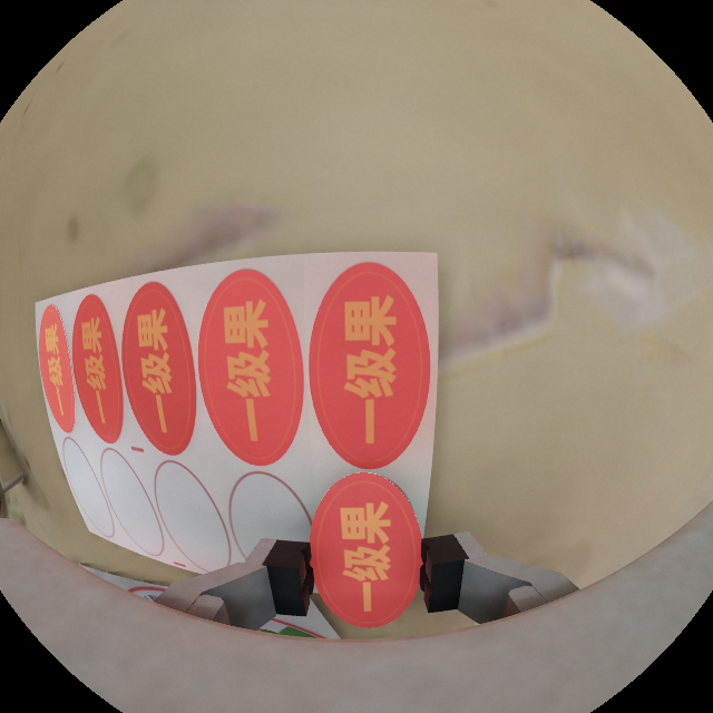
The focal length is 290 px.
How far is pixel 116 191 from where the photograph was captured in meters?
0.07

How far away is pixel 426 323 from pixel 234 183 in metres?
0.07

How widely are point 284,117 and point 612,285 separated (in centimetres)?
12.9

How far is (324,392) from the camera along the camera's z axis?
81mm

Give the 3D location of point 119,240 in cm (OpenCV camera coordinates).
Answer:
(-8.8, -4.3, 7.8)

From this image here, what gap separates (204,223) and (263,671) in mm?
105

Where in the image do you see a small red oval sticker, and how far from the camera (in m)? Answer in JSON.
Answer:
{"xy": [351, 582], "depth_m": 0.070}

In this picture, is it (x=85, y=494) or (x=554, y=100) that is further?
(x=85, y=494)

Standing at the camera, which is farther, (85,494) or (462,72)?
(85,494)

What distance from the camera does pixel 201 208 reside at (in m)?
0.08

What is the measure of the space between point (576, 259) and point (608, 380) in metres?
0.05

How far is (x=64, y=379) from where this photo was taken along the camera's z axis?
83mm

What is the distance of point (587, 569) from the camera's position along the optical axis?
9.8cm

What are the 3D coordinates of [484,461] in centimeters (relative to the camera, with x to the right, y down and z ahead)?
(4.2, 3.5, 8.7)

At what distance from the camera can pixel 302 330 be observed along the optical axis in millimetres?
79

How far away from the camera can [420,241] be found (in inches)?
3.06

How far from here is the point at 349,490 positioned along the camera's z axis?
0.07 metres
